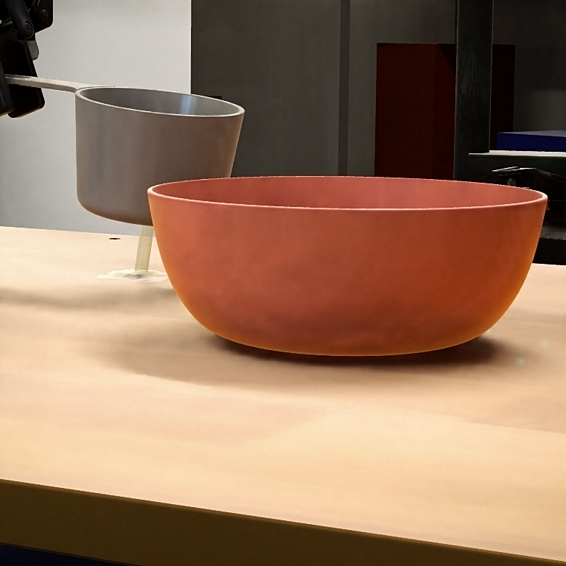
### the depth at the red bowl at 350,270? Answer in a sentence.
The z-distance from the camera to the red bowl at 350,270 is 0.718 m.

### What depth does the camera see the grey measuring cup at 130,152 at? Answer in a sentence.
Measured from the camera, the grey measuring cup at 130,152 is 0.902 m away.

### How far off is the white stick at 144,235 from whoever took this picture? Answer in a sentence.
From the viewpoint of this photo, the white stick at 144,235 is 1.015 m away.

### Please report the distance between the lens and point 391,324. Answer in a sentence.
From the lens, point 391,324 is about 0.733 m away.

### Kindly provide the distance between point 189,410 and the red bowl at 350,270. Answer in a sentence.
As the crow flies, point 189,410 to the red bowl at 350,270 is 0.100 m.

